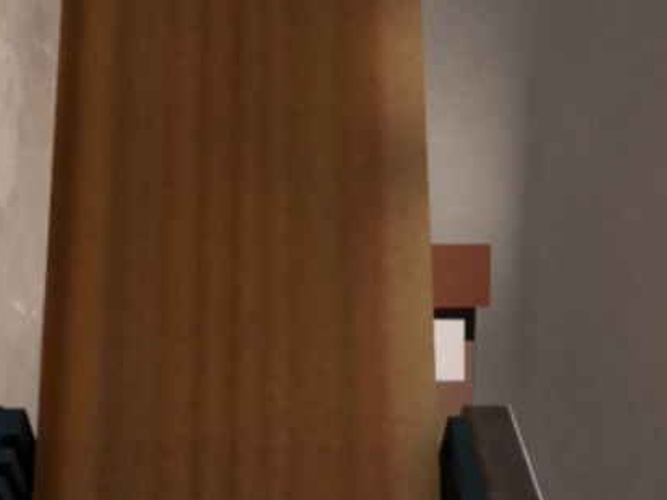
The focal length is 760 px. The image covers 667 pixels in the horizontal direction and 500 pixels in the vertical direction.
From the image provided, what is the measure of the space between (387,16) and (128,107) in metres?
0.038

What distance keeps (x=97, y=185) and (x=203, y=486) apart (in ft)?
0.136

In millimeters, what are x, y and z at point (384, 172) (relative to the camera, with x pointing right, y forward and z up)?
(7, 103, 10)

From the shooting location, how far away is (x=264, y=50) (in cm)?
10.5

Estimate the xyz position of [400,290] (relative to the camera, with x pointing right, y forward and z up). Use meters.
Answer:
(0.009, 0.100, -0.005)

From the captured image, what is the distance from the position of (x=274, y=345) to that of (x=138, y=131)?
3.4 centimetres

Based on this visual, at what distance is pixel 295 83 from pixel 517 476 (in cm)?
5.8

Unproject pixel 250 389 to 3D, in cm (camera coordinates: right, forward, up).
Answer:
(-1.1, 9.6, -1.8)

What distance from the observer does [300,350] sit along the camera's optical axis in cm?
9.7

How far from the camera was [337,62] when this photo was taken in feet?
0.345

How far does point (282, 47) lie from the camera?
10.5 centimetres

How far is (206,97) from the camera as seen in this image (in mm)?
103

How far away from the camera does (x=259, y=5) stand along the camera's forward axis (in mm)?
106

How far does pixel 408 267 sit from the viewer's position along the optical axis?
0.100 meters

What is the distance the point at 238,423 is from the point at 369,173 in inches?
1.46

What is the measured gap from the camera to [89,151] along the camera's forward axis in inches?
3.92

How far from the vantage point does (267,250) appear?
99 millimetres

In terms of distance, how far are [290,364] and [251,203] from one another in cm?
2.2
